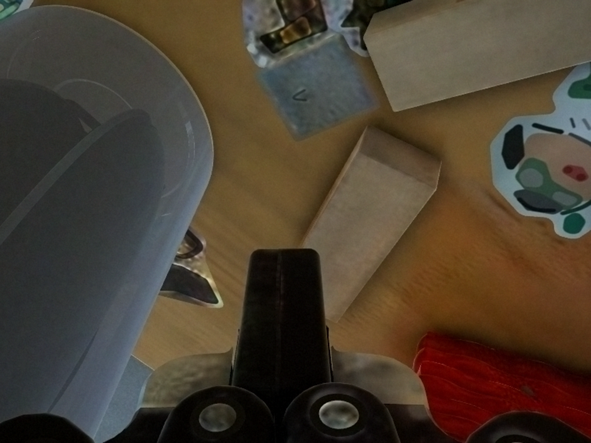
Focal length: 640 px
Judging by eye, the wooden block seen at column 348, row 250 is 8.3in from the camera.
Judging by eye, the spot at pixel column 298, row 186 is 8.6in from the camera.
Judging by eye, the spot at pixel column 353, row 418 is 2.7in from the camera.
Judging by eye, the spot at pixel column 500, row 68 is 6.1in from the camera.
Judging by eye, the spot at pixel column 272, row 441 is 2.7in from the camera.
Judging by eye, the spot at pixel column 428, row 16 is 6.0in from the camera.
From the lens, the spot at pixel column 415, row 406 is about 3.1in away.
